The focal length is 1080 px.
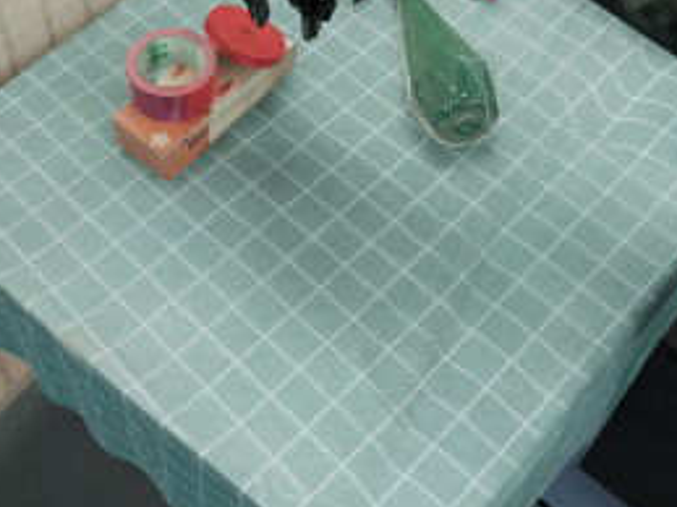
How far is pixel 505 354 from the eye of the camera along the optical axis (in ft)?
3.62

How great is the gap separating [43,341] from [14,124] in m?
0.27

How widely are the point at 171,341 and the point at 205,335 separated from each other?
0.114 feet

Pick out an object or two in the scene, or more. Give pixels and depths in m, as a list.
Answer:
- green spray bottle (437, 58): 1.180 m
- red tape roll (171, 98): 1.134 m
- red round lid (239, 37): 1.181 m

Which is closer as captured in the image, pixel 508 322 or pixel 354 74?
pixel 508 322

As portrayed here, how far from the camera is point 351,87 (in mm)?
1272

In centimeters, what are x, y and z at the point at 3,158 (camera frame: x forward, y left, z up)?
(118.9, 38.1, 10.8)

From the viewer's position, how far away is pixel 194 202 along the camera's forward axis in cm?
117.3

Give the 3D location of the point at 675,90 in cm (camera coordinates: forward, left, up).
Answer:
(129.6, -38.9, 19.2)

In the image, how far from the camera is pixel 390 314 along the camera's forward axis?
1116 mm

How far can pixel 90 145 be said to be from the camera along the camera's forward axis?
3.957 feet

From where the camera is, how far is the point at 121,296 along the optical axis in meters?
1.11

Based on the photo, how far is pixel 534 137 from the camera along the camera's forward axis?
1248 mm

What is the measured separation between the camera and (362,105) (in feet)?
4.13

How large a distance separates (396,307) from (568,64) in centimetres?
40.0

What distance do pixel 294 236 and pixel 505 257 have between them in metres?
0.22

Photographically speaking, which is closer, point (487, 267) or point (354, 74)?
point (487, 267)
